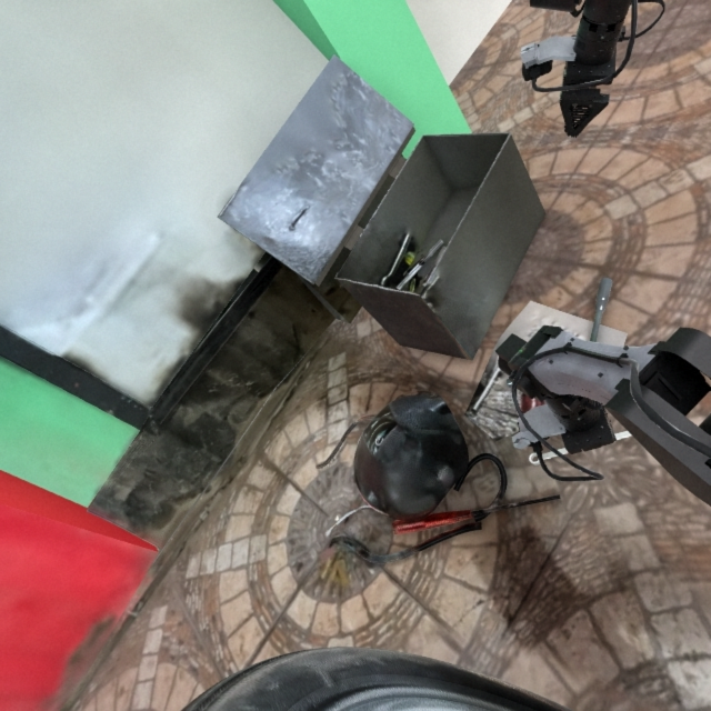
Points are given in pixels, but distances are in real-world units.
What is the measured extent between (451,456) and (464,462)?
0.093 ft

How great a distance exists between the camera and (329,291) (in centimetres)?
129.9

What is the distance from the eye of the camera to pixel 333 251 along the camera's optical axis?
1.034 m

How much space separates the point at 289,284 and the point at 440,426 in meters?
0.578

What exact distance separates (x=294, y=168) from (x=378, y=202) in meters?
0.371

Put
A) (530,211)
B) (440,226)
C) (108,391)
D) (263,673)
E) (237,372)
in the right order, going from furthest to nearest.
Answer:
(237,372)
(440,226)
(530,211)
(108,391)
(263,673)

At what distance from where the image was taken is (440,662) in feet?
1.768

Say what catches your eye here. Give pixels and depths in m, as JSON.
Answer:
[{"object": "red handled screwdriver", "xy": [439, 521], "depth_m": 0.875}, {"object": "black headlight", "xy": [399, 447], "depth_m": 0.851}, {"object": "dark metal toolbox", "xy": [498, 217], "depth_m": 1.025}]

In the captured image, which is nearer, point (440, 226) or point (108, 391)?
point (108, 391)

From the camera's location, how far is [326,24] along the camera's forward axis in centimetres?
111.1

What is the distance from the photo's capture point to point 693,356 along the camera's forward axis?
1.228 ft

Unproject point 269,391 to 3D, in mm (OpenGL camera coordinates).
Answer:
(-246, -103, -1373)

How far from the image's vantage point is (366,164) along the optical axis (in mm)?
1076

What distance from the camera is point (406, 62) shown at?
126.9 centimetres

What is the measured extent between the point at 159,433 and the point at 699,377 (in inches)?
42.50

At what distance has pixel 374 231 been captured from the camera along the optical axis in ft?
3.550

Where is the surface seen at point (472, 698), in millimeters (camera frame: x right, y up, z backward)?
(124, -363, -509)

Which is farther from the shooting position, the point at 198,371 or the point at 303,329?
the point at 303,329
